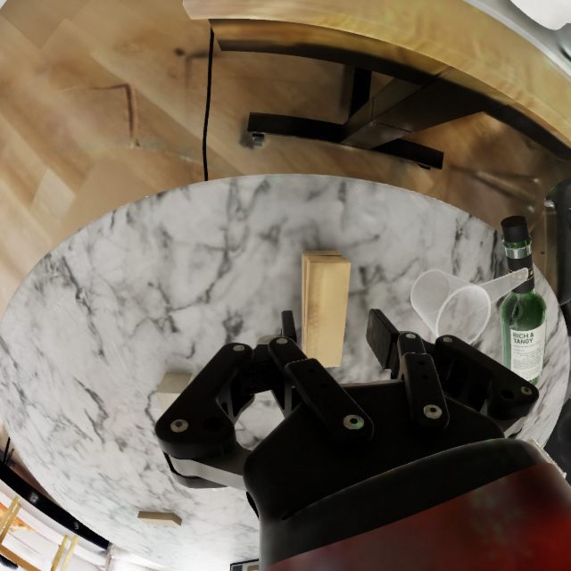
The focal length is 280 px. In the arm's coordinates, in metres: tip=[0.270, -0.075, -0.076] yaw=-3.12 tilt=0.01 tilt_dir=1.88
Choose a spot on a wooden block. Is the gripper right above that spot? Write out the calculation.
Wooden block: at (328, 317)
Where the gripper would land: (329, 318)
Offset right in the picture ≈ -0.001 m
Offset up in the picture ≈ 0.001 m
Picture right, in the arm's axes = (cos(yaw), sin(yaw)) = (cos(-3.12), sin(-3.12)) = (-1.000, -0.022)
Picture up, in the arm's axes = (-sin(yaw), cos(yaw)) = (0.022, -1.000)
Move = offset right × picture right + offset up × picture up = -0.001 × (-1.000, -0.022) + 0.001 × (0.022, -1.000) = (0.001, -0.001) m
Target = tip + move = (0.270, -0.075) + (0.001, -0.001) = (0.271, -0.076) m
Distance to move = √(0.001² + (-0.001)²) = 0.001 m
Lined up (within 0.02 m)? 0.001 < 0.02, so yes
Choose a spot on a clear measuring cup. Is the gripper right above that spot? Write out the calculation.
Clear measuring cup: at (463, 307)
Where the gripper would land: (329, 318)
Offset right in the picture ≈ 0.108 m
Offset up in the picture ≈ 0.002 m
Picture right, in the arm's axes = (cos(yaw), sin(yaw)) = (cos(-3.12), sin(-3.12)) = (-1.000, -0.022)
Picture up, in the arm's axes = (-sin(yaw), cos(yaw)) = (0.022, -1.000)
Move = offset right × picture right + offset up × picture up = 0.108 × (-1.000, -0.022) + 0.002 × (0.022, -1.000) = (-0.108, -0.004) m
Target = tip + move = (0.270, -0.075) + (-0.108, -0.004) = (0.162, -0.079) m
Distance to move = √((-0.108)² + (-0.004)²) = 0.108 m
Lined up (within 0.02 m)? 0.108 ≥ 0.02, so no
